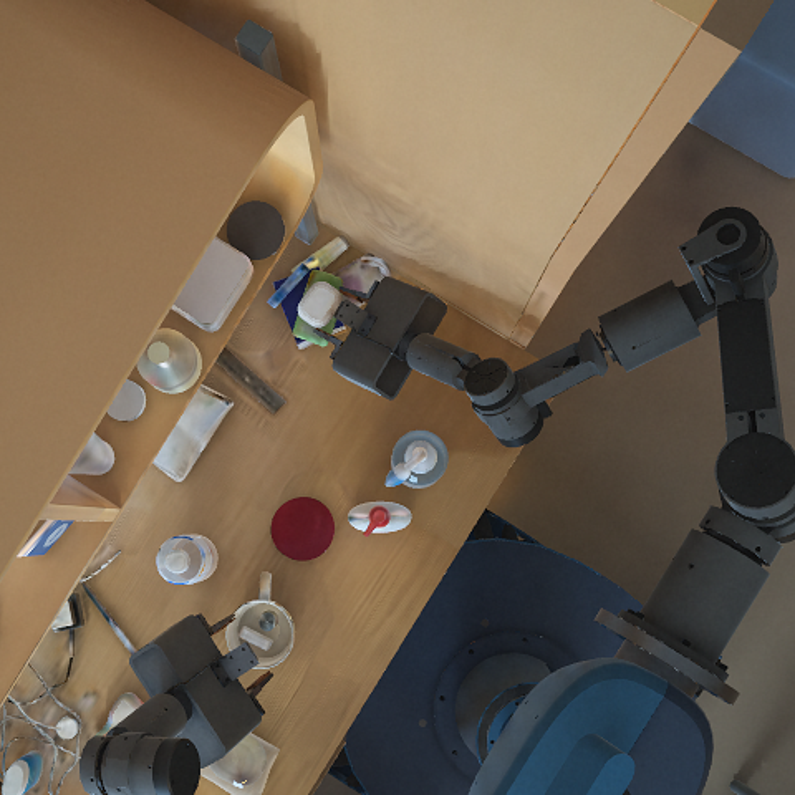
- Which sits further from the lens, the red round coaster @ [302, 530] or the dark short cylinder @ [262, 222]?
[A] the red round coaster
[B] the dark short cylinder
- [A] the red round coaster
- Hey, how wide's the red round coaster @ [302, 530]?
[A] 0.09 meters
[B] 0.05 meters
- [A] 0.09 meters
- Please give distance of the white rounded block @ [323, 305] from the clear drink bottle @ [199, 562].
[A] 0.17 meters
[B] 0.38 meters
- [B] 0.38 meters
